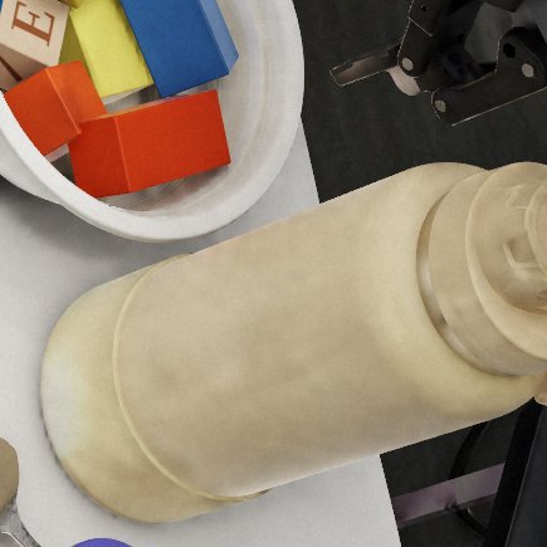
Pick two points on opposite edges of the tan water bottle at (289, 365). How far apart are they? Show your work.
Actual size ≈ 8.9 cm
Endpoints: (243, 234), (326, 470)
Apparent size = √((326 - 243)² + (470 - 234)²) = 250 px
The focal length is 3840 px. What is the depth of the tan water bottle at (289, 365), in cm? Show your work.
Distance = focal length · actual size / apparent size = 3840 · 8.9 / 250 = 136.7 cm
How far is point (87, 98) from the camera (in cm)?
143.3
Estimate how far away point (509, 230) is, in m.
1.261
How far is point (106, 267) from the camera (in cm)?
146.8
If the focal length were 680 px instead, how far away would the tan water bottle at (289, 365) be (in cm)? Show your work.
Distance = focal length · actual size / apparent size = 680 · 8.9 / 250 = 24.2 cm
